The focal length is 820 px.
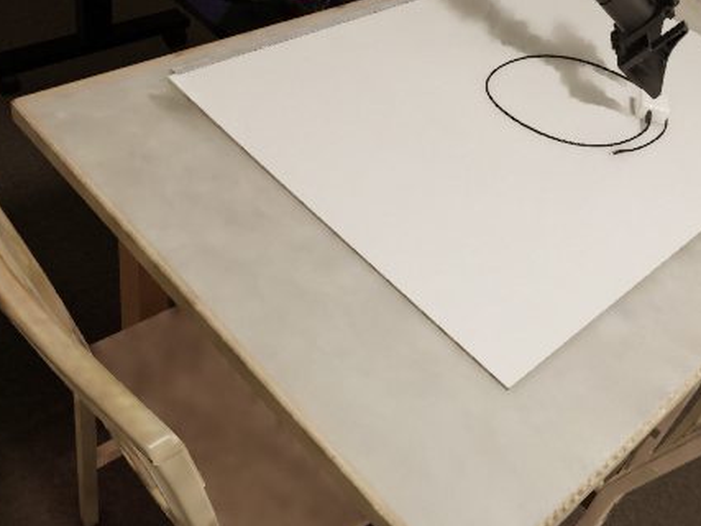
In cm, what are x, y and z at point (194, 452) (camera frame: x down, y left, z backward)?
(23.8, 19.5, -105.5)

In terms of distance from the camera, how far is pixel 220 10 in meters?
1.253

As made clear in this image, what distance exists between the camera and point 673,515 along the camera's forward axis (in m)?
1.628

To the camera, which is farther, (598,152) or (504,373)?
(598,152)

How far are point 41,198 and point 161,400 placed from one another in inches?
39.80

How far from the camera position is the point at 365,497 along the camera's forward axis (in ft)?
2.346

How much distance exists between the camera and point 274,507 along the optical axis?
1.023 metres

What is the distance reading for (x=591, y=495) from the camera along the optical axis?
1.158 m

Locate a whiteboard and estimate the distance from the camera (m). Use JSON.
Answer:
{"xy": [345, 99], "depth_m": 1.095}

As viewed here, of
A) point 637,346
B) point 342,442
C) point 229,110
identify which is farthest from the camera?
point 229,110

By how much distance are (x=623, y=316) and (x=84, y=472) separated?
0.853 meters

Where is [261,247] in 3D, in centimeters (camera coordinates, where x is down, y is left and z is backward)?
(-1.7, 9.5, -89.3)

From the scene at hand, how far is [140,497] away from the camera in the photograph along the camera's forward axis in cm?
148.2

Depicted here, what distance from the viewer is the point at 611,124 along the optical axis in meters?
1.171

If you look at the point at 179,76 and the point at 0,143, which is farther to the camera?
the point at 0,143

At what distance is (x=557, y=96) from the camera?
1.197 metres

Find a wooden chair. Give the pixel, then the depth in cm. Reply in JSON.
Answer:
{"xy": [169, 388], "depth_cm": 111.2}

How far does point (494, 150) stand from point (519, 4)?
422 millimetres

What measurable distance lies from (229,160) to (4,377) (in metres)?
0.871
